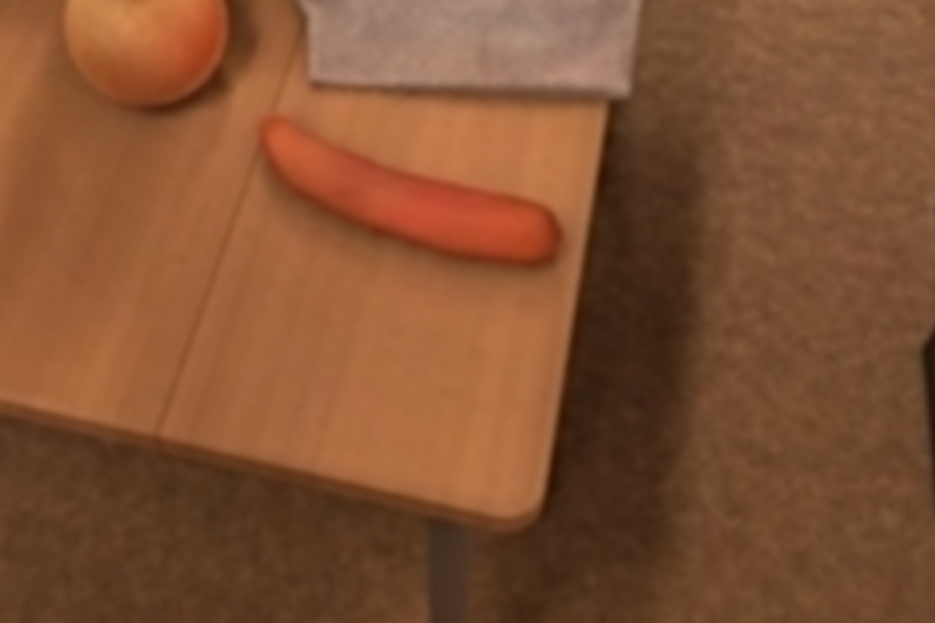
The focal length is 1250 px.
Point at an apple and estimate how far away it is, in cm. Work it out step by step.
Location: (151, 54)
Endpoints: (65, 25), (225, 25)
Span in the image = 225 - 65 = 160 px
Real span ~ 6.8 cm
Depth = focal length * real span / span in the image = 1250 * 6.8 / 160 = 53.1 cm
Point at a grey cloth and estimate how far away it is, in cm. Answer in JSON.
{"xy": [551, 22], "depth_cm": 55.9}
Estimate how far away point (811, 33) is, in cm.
114.9
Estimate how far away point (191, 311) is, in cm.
49.6
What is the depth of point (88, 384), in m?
0.48
